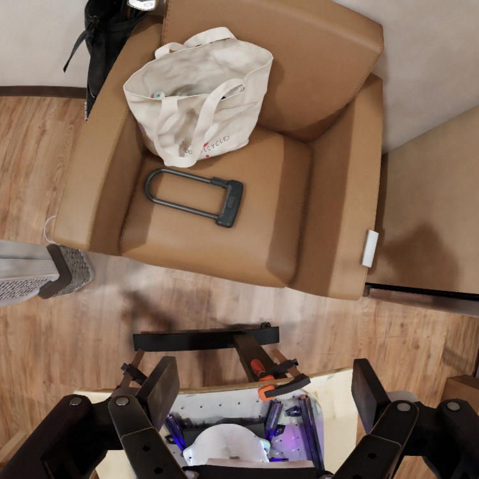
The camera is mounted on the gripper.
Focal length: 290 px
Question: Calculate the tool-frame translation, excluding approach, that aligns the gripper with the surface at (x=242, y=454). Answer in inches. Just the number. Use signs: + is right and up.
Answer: [-2.2, -13.7]

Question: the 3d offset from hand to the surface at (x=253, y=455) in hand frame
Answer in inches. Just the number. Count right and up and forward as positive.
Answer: [-1.4, -14.4, 9.9]

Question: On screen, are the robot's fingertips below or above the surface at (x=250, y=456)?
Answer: Above

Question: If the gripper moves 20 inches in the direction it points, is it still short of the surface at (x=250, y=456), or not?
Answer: No

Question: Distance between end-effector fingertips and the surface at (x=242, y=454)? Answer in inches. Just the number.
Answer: 16.7

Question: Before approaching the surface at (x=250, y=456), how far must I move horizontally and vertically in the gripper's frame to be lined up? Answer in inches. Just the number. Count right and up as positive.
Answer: [-1.7, -14.1]

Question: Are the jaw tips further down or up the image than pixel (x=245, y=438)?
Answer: Up

